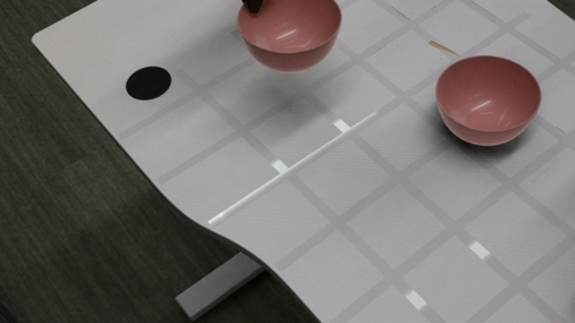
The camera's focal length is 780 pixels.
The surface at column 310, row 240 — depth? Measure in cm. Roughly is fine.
It's about 84 centimeters away.
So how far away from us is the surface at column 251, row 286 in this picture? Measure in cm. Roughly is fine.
Around 161 centimeters.
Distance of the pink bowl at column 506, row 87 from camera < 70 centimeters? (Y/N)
N.
